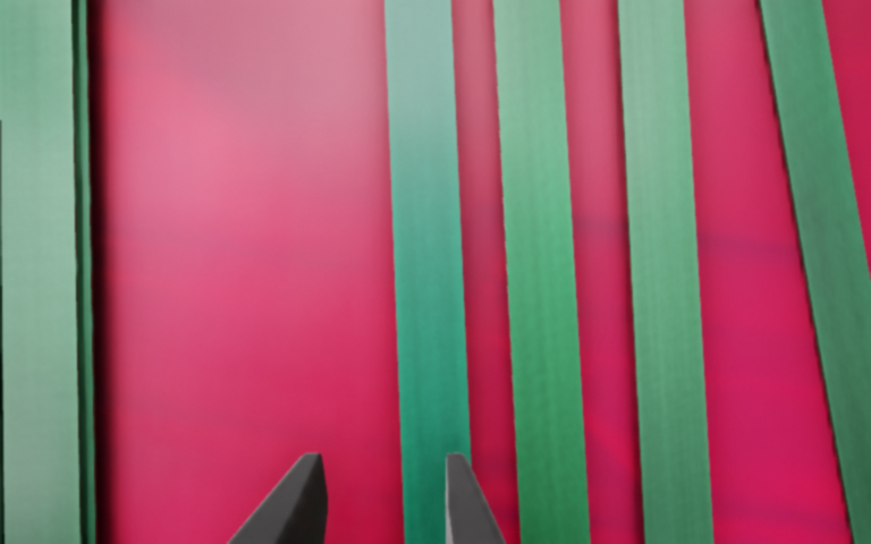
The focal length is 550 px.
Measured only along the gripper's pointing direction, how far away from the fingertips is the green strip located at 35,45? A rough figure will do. 6 cm
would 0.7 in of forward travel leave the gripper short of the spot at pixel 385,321 Yes
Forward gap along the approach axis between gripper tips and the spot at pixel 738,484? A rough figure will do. 2 cm
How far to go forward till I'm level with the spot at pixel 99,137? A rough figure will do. 6 cm
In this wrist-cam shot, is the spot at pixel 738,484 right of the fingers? Yes
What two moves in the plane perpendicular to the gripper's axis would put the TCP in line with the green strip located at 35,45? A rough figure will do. Left by 8 cm; up by 6 cm
